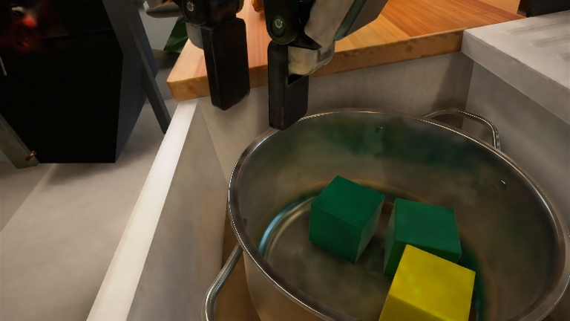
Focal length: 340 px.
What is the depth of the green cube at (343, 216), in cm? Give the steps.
Real span ~ 4.0 cm
Opposite edges: (326, 249), (361, 185)
Span in the image = sqrt((361 - 326)**2 + (249 - 185)**2) = 73 px
Distance from the camera = focal length * real span / span in the image = 340 * 4.0 / 73 = 18.6 cm
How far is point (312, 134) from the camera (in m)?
0.192
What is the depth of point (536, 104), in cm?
15.0
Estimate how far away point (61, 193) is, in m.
1.143
